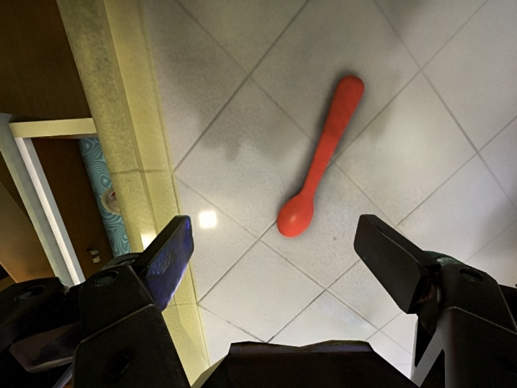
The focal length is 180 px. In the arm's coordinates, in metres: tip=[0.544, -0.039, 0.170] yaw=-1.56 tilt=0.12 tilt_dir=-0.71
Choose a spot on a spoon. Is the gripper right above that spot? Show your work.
Spoon: at (297, 211)
Spot straight below the gripper: (261, 189)
Error right in the image: about 0.034 m
Error up in the image: about -0.019 m
Image right, in the arm's axes = (cos(yaw), sin(yaw)) = (cos(-1.56), sin(-1.56)) = (0.011, -1.000)
Image up, in the arm's axes = (-sin(yaw), cos(yaw)) = (1.000, 0.011)
Move = error right * image right + error up * image up = 0.034 * (0.011, -1.000) + (-0.019) * (1.000, 0.011) = (-0.019, -0.034) m
New position = tip + move = (0.544, -0.039) + (-0.019, -0.034) = (0.525, -0.073) m
Distance to move = sqrt((-0.019)^2 + (-0.034)^2) = 0.039 m
Lined up (within 0.02 m)? 0.039 >= 0.02, so no
